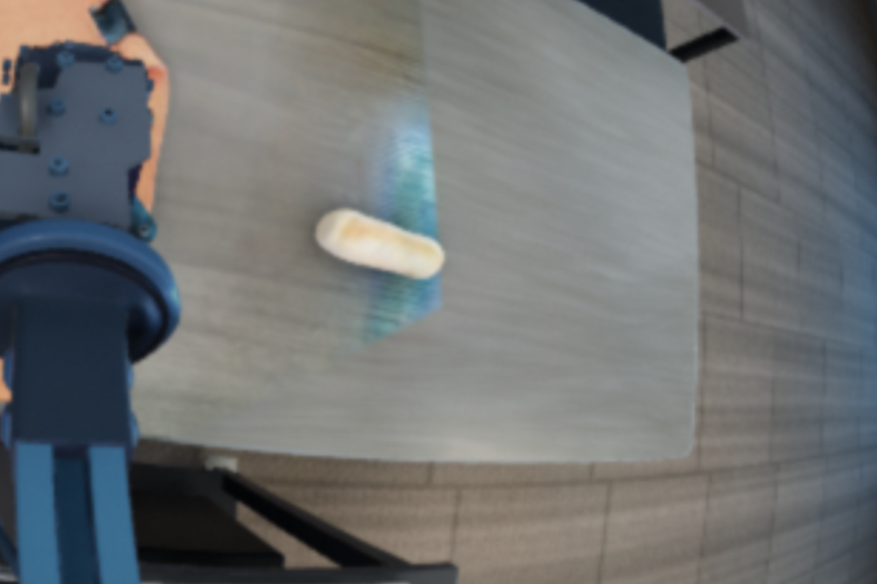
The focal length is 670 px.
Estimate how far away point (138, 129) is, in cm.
15.9
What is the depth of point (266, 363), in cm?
41.8
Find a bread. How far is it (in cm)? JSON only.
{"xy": [388, 240], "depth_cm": 44.4}
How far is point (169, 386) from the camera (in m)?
0.38
